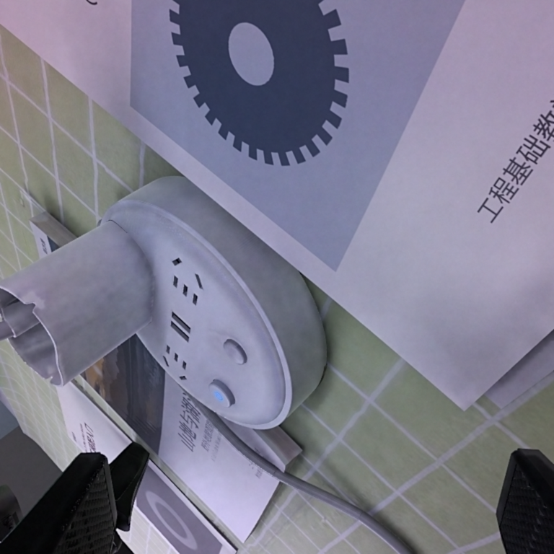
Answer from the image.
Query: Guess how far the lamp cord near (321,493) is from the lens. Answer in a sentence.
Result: In this image, the depth of the lamp cord near (321,493) is roughly 32cm.
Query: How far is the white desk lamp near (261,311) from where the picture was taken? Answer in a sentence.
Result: Measured from the camera, the white desk lamp near (261,311) is 23cm away.
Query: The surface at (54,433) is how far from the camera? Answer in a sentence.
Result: From the viewpoint of this photo, the surface at (54,433) is 88cm away.
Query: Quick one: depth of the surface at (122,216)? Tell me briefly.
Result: The camera is separated from the surface at (122,216) by 26cm.
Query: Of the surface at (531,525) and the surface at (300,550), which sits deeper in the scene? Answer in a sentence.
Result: Of the surface at (531,525) and the surface at (300,550), the more remote from the camera is the surface at (300,550).
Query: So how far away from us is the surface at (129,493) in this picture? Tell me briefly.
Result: The scene depth at the surface at (129,493) is 52cm.
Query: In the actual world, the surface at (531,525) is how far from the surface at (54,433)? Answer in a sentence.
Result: Measured point to point, the surface at (531,525) and the surface at (54,433) are 89cm apart.
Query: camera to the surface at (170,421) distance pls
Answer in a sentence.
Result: Looking through the camera, the surface at (170,421) is about 43cm away.
